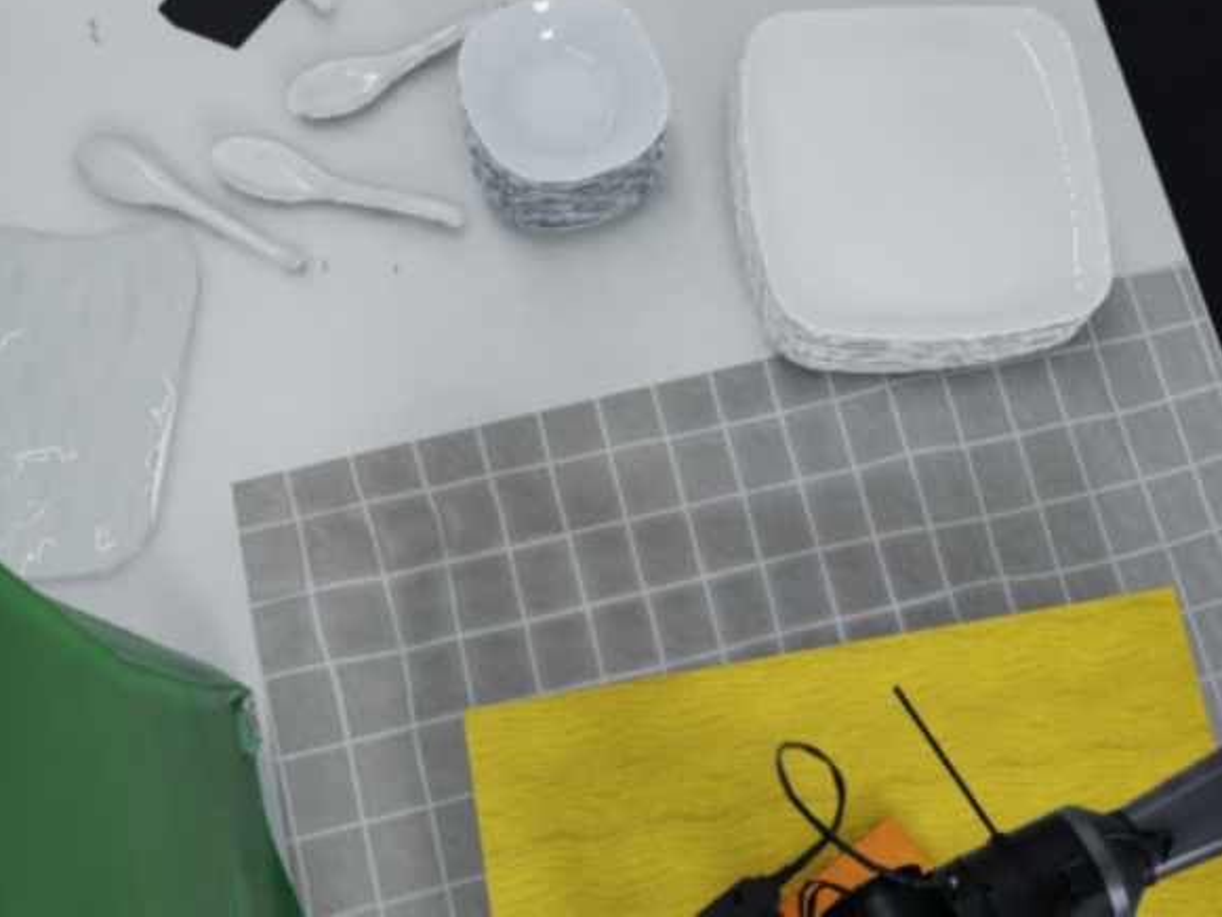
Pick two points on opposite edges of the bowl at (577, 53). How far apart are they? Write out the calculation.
True size ≈ 12.7 cm
Endpoints: (469, 118), (658, 55)
Size in the image = sqrt((658 - 469)^2 + (118 - 55)^2) = 199 px
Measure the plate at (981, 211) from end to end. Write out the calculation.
True size ≈ 23.9 cm
Endpoints: (746, 183), (1097, 159)
Size in the image = sqrt((1097 - 746)^2 + (183 - 159)^2) = 352 px
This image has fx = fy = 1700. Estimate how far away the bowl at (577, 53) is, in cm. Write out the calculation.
Distance = focal length * true size / size in the image = 1700 * 12.7 / 199 = 108.5 cm
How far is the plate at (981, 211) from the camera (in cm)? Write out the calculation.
Distance = focal length * true size / size in the image = 1700 * 23.9 / 352 = 115.4 cm
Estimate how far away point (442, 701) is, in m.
1.034
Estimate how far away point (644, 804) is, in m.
0.953
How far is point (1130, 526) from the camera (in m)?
1.143
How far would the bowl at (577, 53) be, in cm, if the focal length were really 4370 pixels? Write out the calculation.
Distance = focal length * true size / size in the image = 4370 * 12.7 / 199 = 278.9 cm
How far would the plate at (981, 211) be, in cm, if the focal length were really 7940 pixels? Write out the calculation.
Distance = focal length * true size / size in the image = 7940 * 23.9 / 352 = 539.1 cm
